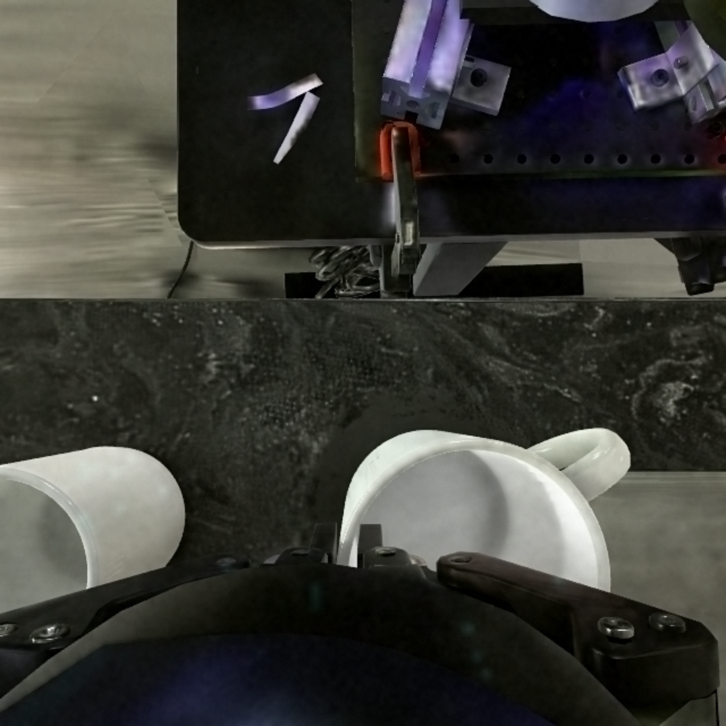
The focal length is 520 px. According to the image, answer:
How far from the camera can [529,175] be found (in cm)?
38.1

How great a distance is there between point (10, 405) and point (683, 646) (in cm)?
28.7

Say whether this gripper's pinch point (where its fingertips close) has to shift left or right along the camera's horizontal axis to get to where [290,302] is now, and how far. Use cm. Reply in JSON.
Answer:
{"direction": "left", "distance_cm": 3.1}

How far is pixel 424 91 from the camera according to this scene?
13.34 inches

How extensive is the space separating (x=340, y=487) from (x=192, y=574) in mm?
145

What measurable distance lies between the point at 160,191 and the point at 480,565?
1210 mm

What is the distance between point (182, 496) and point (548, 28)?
40.6 centimetres

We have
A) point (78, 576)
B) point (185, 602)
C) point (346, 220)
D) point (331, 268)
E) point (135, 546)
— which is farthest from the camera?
point (331, 268)

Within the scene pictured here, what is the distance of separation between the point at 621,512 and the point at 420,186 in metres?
0.290

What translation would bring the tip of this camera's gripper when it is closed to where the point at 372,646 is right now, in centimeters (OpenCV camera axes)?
(0.6, -4.9, -14.5)

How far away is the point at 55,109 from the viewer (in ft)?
3.810

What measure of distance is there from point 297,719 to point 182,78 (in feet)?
1.504

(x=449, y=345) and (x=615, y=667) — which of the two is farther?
(x=449, y=345)

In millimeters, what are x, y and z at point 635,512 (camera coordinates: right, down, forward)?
(207, 113, 395)

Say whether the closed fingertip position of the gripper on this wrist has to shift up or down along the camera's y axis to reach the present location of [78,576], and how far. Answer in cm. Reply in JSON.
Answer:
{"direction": "down", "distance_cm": 3.5}

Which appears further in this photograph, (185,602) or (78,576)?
(78,576)

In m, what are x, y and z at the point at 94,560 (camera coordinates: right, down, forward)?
(-0.086, 0.064, 0.167)

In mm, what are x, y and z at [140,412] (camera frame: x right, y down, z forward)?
(-111, 24, 257)

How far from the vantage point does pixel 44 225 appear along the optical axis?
1.143 metres

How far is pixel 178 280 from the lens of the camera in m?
1.127

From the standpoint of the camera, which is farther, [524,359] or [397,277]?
[397,277]

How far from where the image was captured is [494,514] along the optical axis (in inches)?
9.24

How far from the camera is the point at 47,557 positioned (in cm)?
23.8

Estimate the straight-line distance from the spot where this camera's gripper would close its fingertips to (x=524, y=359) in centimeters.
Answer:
13.8

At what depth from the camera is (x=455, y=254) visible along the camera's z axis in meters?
0.732

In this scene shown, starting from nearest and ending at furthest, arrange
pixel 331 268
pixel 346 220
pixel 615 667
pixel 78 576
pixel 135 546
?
pixel 615 667 < pixel 135 546 < pixel 78 576 < pixel 346 220 < pixel 331 268

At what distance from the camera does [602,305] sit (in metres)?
0.261
